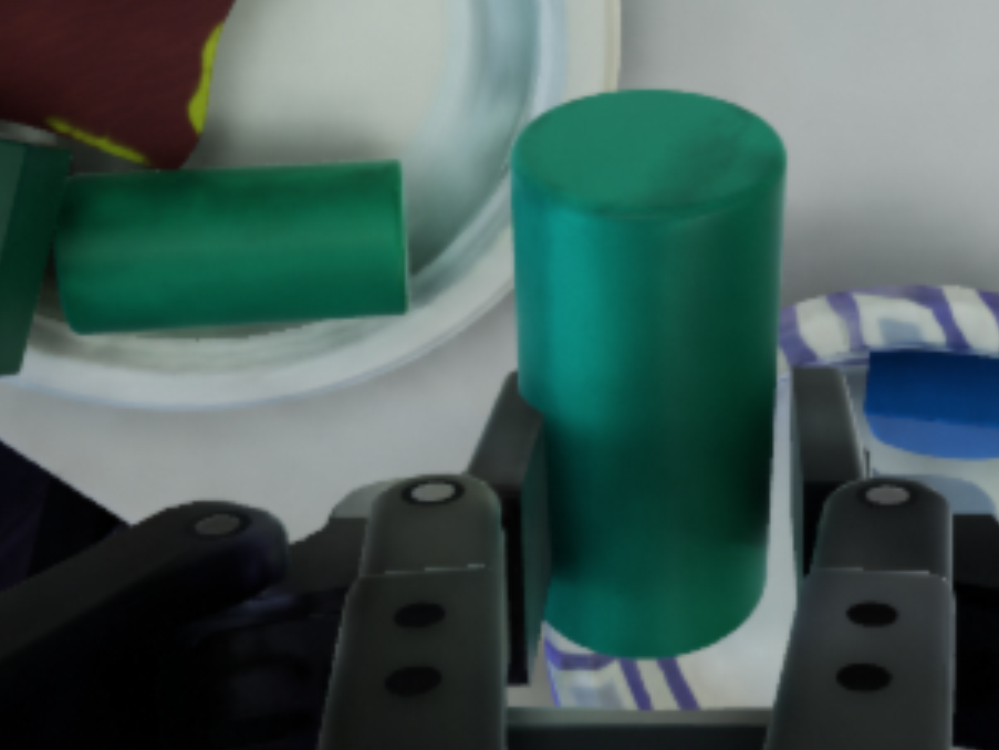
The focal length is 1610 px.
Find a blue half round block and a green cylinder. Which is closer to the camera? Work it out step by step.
Blue half round block: at (987, 396), depth ≈ 32.9 cm
Green cylinder: at (635, 499), depth ≈ 17.5 cm
Comparison: 17.5 < 32.9
Closer: green cylinder
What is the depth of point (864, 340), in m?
0.323
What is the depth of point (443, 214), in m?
0.316
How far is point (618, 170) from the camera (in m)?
0.166
